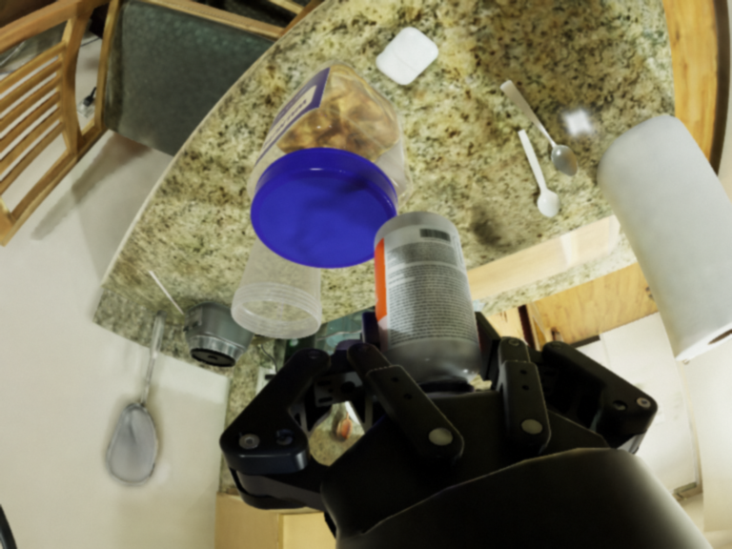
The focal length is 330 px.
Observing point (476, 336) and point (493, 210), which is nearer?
point (476, 336)

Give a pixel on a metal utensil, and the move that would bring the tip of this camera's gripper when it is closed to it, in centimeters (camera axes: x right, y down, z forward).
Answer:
(560, 152), offset (22.9, -19.1, 18.6)

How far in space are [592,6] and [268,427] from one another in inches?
16.63

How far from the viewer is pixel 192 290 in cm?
67.4

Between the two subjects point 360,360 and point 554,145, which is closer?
point 360,360

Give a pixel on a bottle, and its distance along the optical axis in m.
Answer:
(435, 350), 0.127 m

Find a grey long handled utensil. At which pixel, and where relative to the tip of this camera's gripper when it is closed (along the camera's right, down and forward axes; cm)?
(138,445), offset (-60.3, 40.3, 43.0)

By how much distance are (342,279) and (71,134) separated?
0.802 meters

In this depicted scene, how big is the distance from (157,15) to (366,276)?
728 mm

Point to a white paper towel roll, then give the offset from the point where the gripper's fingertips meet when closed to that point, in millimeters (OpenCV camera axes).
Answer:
(687,281), offset (302, -20, 47)

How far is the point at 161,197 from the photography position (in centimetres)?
43.5

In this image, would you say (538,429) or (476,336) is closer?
(538,429)

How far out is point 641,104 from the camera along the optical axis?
0.898 feet

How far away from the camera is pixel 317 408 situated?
120 millimetres

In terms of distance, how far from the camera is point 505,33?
244mm

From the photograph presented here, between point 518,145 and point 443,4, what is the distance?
0.661 ft

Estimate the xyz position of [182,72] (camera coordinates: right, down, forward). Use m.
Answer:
(-0.400, -0.439, 0.538)

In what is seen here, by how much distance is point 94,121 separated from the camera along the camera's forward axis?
628mm

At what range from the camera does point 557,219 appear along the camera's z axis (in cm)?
47.1

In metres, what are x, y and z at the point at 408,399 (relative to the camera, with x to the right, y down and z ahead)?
(0.012, 0.035, 0.087)

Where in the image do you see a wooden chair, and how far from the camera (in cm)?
(141, 97), 56.6 cm

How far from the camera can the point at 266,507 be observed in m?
0.076
